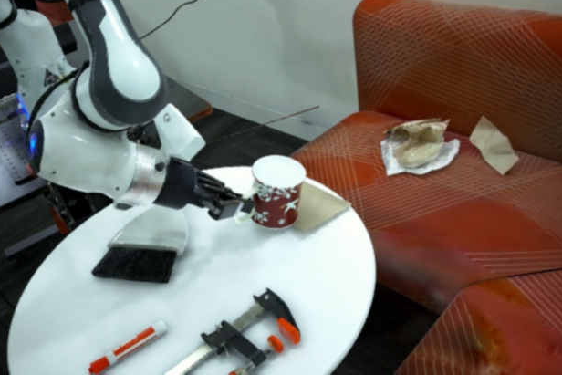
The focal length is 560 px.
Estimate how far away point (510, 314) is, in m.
1.089
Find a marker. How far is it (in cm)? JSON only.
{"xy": [122, 348], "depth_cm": 81.5}
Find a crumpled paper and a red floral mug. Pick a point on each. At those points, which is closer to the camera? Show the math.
Crumpled paper: pixel (418, 151), depth ≈ 152.4 cm
Red floral mug: pixel (271, 172), depth ≈ 94.9 cm
Depths: 94.9 < 152.4
Closer: red floral mug
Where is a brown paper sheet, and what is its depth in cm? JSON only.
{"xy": [316, 200], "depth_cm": 102.9}
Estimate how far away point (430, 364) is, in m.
1.030
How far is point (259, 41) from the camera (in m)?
2.408
